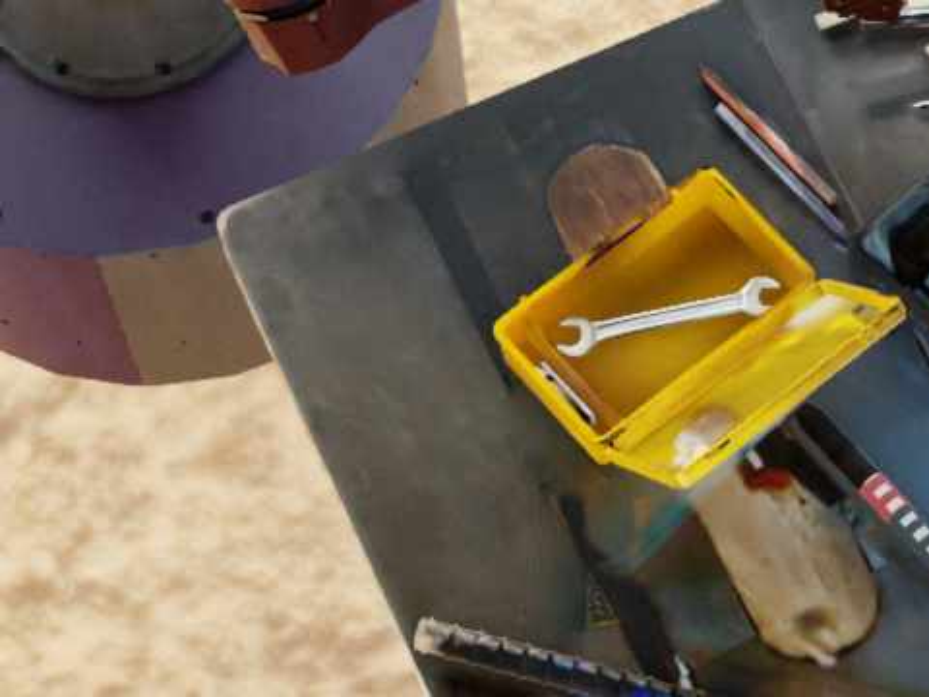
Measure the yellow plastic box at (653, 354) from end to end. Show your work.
Physical span ≈ 18.1 cm
Opposite edges: (563, 425), (791, 246)
Apparent span = √((791 - 563)² + (425 - 246)²) = 290 px
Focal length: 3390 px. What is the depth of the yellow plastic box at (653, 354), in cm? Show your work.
Distance from the camera = focal length · physical span / apparent span = 3390 · 18.1 / 290 = 211.6 cm
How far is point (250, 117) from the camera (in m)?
2.86
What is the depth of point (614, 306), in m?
2.10
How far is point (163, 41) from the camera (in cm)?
285.8
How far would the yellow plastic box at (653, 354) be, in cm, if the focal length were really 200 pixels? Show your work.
Distance from the camera = focal length · physical span / apparent span = 200 · 18.1 / 290 = 12.5 cm
